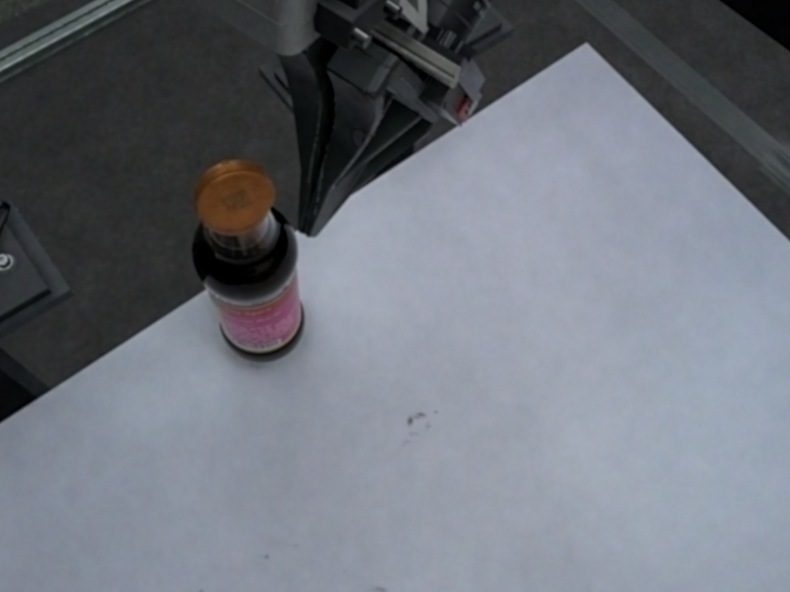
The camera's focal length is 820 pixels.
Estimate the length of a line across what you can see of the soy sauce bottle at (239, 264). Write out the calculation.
Real span ~ 6.3 cm
Endpoints: (200, 280), (297, 242)
Span in pixels = sqrt((297 - 200)**2 + (280 - 242)**2) = 104 px
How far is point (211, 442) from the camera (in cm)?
61.1
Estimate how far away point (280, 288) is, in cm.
51.3
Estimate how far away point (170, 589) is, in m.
0.57
